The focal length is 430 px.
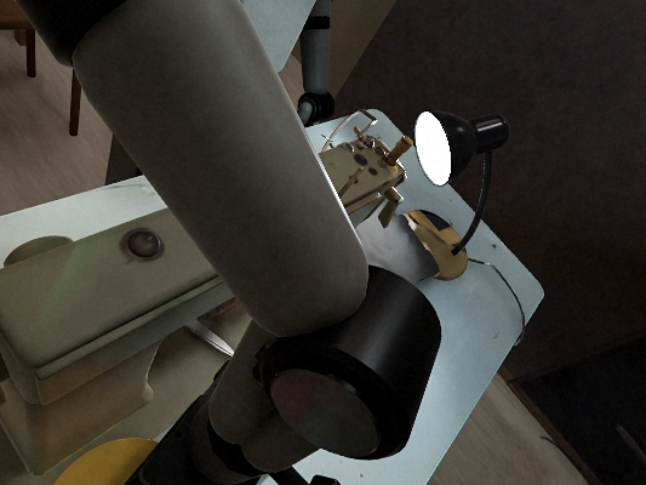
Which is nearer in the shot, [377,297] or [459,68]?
[377,297]

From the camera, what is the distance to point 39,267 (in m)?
0.246

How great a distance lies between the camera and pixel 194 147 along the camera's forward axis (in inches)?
5.02

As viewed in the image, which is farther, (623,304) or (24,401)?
(623,304)

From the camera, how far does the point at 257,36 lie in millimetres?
143

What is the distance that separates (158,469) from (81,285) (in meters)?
0.123

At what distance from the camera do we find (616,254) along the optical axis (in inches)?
55.28

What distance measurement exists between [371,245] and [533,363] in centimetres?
137.5

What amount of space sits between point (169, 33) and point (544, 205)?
157.9cm

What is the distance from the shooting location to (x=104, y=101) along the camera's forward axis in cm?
12.8

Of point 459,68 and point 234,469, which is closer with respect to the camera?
point 234,469

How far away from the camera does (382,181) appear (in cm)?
45.9

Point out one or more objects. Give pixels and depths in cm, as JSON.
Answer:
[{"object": "black desk lamp", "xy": [440, 144], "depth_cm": 60.6}]

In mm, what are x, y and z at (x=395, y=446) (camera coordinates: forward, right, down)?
(158, 27, 75)

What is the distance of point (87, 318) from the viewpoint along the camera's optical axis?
0.243 metres

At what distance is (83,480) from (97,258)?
7.77 inches

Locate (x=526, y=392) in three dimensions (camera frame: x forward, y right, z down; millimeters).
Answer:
(1835, 852, 628)

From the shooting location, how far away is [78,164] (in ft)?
4.699
